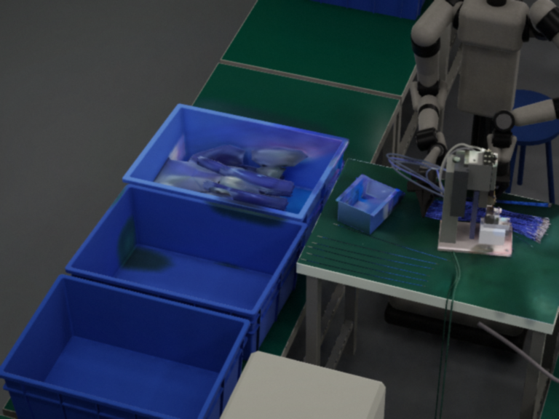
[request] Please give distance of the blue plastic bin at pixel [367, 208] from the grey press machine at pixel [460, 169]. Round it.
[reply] 0.4 m
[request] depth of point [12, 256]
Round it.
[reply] 5.6 m
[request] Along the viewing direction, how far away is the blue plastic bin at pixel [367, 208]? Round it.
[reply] 4.6 m
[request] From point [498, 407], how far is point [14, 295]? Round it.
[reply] 1.8 m
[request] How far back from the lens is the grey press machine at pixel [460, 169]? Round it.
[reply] 4.3 m
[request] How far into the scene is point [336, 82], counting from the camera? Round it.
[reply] 5.5 m
